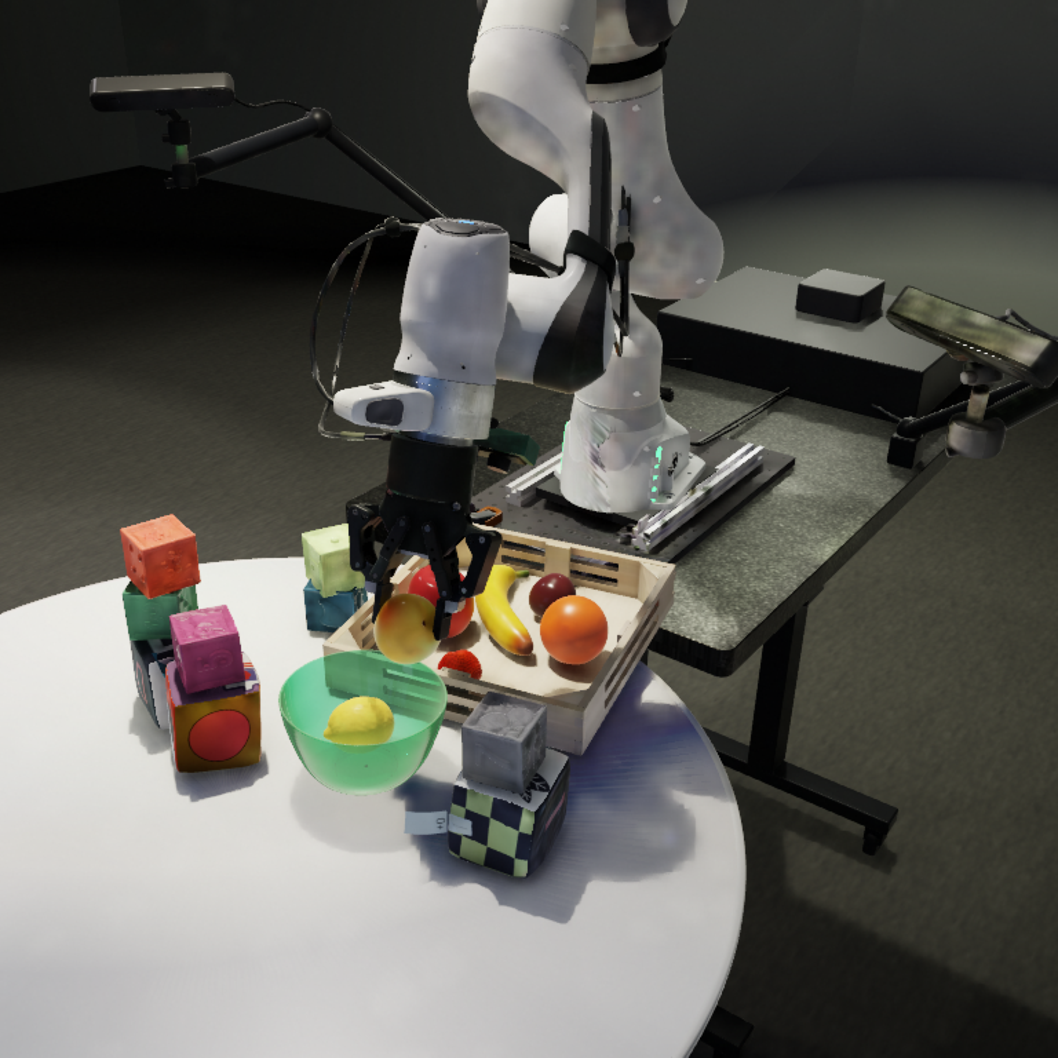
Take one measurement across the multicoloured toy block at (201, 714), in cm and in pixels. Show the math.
Actual size ≈ 8.0 cm
Edges: (169, 718), (260, 707)
Size in pixels = √((260 − 169)² + (718 − 707)²) = 92 px
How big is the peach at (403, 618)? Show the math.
Actual size ≈ 6.1 cm
Edges: (400, 593), (411, 663)
Size in pixels = √((411 − 400)² + (663 − 593)²) = 71 px
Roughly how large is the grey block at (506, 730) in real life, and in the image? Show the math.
Actual size ≈ 7.5 cm
Edges: (491, 786), (515, 697)
Size in pixels = √((515 − 491)² + (786 − 697)²) = 92 px
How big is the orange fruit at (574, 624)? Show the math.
Actual size ≈ 7.1 cm
Edges: (574, 595), (574, 663)
Size in pixels = 663 − 595 = 68 px
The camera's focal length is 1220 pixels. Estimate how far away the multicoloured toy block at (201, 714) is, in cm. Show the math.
Depth = focal length × actual size ÷ size in pixels = 1220 × 8.0 ÷ 92 = 106.1 cm
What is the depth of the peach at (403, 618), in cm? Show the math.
Depth = focal length × actual size ÷ size in pixels = 1220 × 6.1 ÷ 71 = 104.8 cm
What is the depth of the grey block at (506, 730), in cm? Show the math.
Depth = focal length × actual size ÷ size in pixels = 1220 × 7.5 ÷ 92 = 99.5 cm
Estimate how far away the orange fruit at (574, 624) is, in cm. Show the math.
Depth = focal length × actual size ÷ size in pixels = 1220 × 7.1 ÷ 68 = 127.4 cm
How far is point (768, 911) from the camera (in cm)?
241.7
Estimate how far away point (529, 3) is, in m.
1.107
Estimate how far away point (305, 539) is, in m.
1.320
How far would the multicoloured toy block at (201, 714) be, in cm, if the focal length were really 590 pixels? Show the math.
Depth = focal length × actual size ÷ size in pixels = 590 × 8.0 ÷ 92 = 51.3 cm
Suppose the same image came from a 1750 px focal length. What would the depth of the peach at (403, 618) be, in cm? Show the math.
Depth = focal length × actual size ÷ size in pixels = 1750 × 6.1 ÷ 71 = 150.4 cm
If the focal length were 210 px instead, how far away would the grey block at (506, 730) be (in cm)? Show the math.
Depth = focal length × actual size ÷ size in pixels = 210 × 7.5 ÷ 92 = 17.1 cm
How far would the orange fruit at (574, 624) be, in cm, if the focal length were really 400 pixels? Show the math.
Depth = focal length × actual size ÷ size in pixels = 400 × 7.1 ÷ 68 = 41.8 cm
